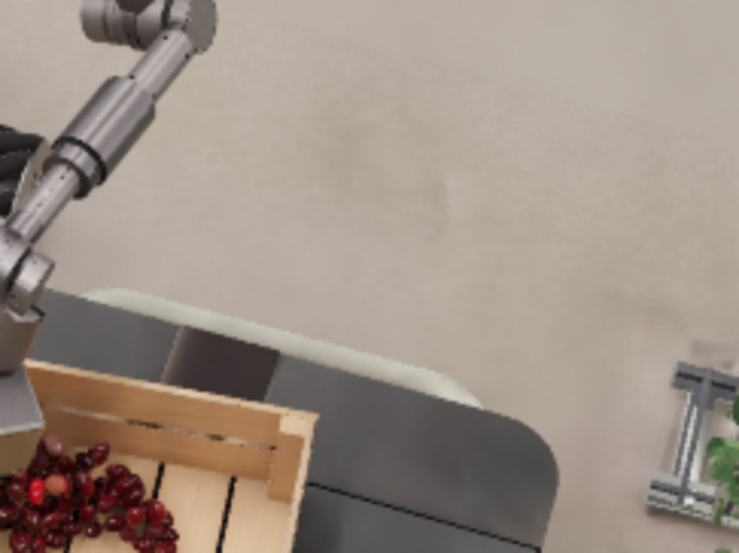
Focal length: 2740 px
How far is the point at (655, 396) located from the point at (491, 80)?
[1] 0.82 m
[2] 0.34 m
[3] 0.52 m
Answer: [3] 0.52 m
Report the depth value at the point at (7, 290).
[1] 5.84 m
[2] 1.52 m
[3] 3.73 m
[4] 2.38 m
Answer: [4] 2.38 m
camera to the point at (144, 360) distance pls
[1] 0.66 m
[2] 1.37 m
[3] 2.84 m
[4] 5.91 m
Answer: [3] 2.84 m
Is it the point at (655, 396) or the point at (253, 436) that's closer to the camera?
[1] the point at (253, 436)
[2] the point at (655, 396)
Answer: [1] the point at (253, 436)
What depth would a depth sensor at the camera report for the point at (1, 463)?
[1] 2.50 m
[2] 1.55 m
[3] 4.05 m
Answer: [1] 2.50 m
does the point at (640, 429) exceed 6.7 m in distance from the camera
[1] Yes
[2] No
Answer: [2] No
Checking: how far is the point at (491, 80) from my camera right now?
[1] 3.71 m
[2] 2.13 m
Answer: [1] 3.71 m
